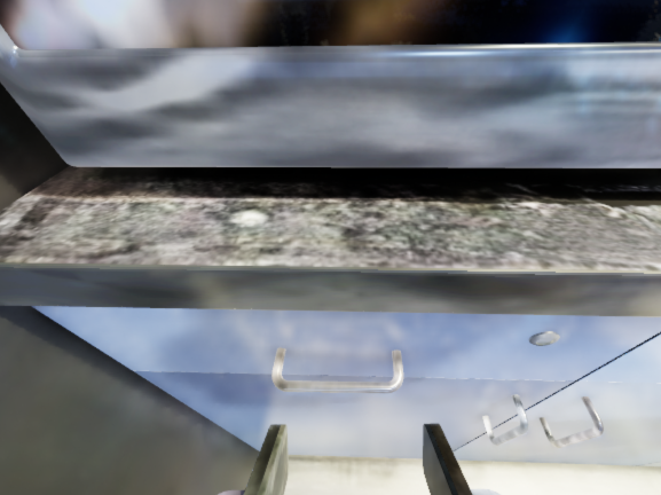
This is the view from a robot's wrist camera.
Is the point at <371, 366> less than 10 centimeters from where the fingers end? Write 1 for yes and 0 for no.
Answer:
0
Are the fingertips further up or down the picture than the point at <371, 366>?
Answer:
The fingertips are further down in the picture.
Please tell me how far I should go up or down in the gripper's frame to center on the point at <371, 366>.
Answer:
The up/down move of the end effector in its own frame that lines it up with the point at <371, 366> is 4.1 centimeters down.
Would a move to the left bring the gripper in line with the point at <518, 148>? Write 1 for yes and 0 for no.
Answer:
0
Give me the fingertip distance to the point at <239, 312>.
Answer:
The point at <239, 312> is located 11.4 centimeters from the end effector's fingertips.
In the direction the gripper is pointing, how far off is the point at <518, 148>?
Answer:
Measured along the approach axis, the fingertips are short of the point at <518, 148> by 3.2 centimeters.
